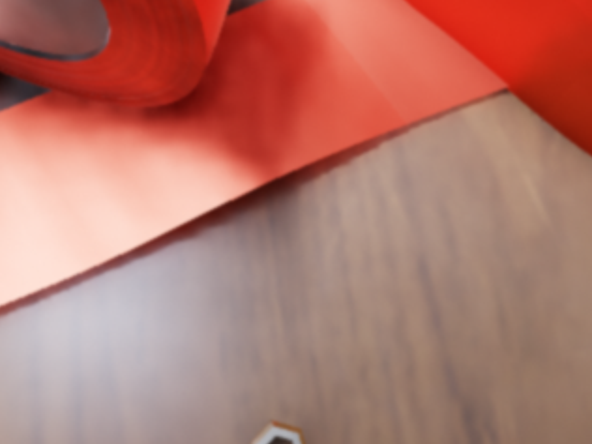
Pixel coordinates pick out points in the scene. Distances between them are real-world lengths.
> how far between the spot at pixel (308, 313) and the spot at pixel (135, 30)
0.064 meters
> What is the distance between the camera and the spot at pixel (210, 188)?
0.135 meters
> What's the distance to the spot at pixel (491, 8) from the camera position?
0.140 meters
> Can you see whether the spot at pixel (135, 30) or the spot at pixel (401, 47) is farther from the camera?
The spot at pixel (401, 47)
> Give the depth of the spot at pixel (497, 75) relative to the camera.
0.149 meters
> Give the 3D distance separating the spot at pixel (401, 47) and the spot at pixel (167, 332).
0.077 meters
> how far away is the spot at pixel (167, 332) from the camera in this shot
0.133 meters
